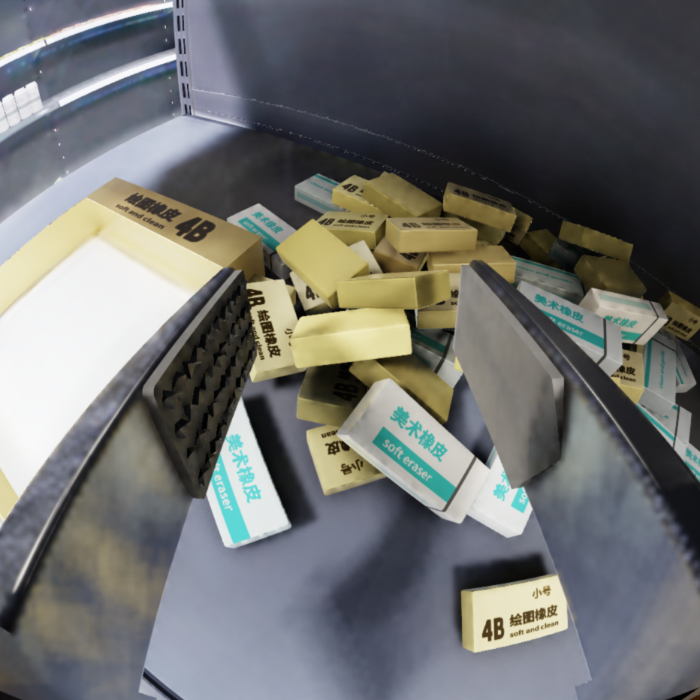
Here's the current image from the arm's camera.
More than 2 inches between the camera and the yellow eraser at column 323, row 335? Yes.
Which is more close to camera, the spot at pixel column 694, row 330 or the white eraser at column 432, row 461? white eraser at column 432, row 461
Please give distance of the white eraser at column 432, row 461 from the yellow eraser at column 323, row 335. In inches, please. 2.0
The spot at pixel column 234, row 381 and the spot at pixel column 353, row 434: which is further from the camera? spot at pixel column 353, row 434
